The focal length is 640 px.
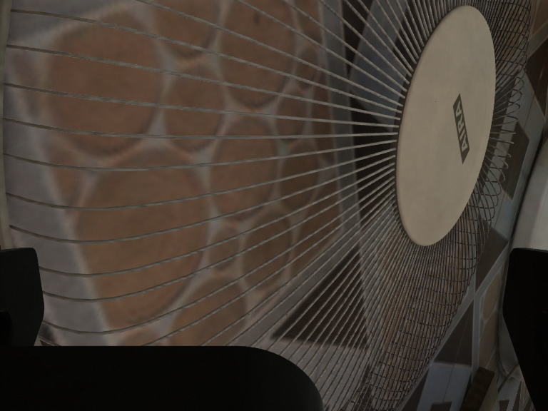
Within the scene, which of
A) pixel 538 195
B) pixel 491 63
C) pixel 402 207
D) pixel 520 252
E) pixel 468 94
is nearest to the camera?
pixel 520 252

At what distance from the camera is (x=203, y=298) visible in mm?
222

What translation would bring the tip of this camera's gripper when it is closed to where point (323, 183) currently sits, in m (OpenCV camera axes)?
(0.020, -0.023, 0.127)

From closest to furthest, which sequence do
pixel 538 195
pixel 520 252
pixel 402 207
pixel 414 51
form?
pixel 520 252
pixel 414 51
pixel 402 207
pixel 538 195

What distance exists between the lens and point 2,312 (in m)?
0.108

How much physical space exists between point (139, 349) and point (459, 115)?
1.011ft

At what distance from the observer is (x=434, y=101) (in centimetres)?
29.8

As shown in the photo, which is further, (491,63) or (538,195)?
(538,195)

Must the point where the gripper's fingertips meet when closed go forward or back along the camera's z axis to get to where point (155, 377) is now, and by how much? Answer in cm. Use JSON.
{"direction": "back", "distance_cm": 8.4}

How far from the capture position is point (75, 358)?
0.133 ft

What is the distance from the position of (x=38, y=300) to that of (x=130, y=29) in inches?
3.65

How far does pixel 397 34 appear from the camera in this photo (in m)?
0.268

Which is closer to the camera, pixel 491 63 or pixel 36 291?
pixel 36 291

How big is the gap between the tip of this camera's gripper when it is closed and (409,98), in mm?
182

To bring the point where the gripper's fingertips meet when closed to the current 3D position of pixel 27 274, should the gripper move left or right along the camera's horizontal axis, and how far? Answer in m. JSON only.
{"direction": "left", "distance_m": 0.045}

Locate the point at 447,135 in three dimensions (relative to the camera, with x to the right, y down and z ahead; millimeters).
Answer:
(86, -35, 319)

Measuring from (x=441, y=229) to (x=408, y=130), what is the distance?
0.271 feet

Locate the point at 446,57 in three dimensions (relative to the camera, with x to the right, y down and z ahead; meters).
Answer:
(0.081, -0.070, 0.301)

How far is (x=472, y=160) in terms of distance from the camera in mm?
357

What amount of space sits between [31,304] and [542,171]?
0.709m

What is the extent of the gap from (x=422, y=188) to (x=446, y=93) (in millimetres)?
47

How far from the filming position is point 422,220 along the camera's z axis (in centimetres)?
32.3

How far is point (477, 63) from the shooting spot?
332mm

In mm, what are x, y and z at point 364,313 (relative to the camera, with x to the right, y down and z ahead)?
(43, 52, 307)

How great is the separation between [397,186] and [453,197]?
6.5cm

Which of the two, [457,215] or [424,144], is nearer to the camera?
[424,144]

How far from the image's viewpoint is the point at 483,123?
35.9 cm
